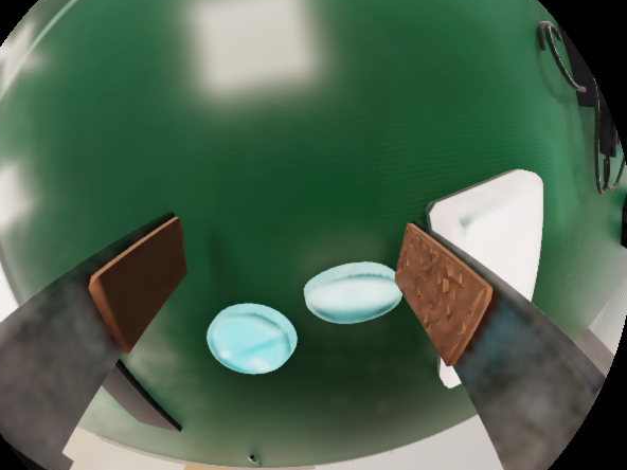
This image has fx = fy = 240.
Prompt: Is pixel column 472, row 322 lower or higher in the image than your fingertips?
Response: Pixel column 472, row 322 is lower in the image.

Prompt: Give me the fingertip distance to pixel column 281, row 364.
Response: About 3.9 in from pixel column 281, row 364.

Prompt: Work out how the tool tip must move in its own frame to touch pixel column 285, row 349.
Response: It needs 0.1 in left, 3.2 in down and 1.0 in forward.

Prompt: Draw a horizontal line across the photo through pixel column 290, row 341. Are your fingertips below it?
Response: No.

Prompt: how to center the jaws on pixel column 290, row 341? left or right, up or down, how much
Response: Roughly 0.0 in left and 2.9 in down.

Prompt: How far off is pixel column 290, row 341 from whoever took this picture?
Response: Close to 5.4 in.

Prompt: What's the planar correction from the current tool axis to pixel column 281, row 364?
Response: The in-plane displacement from the gripper axis to pixel column 281, row 364 amounts to 0.3 in left and 3.8 in down.

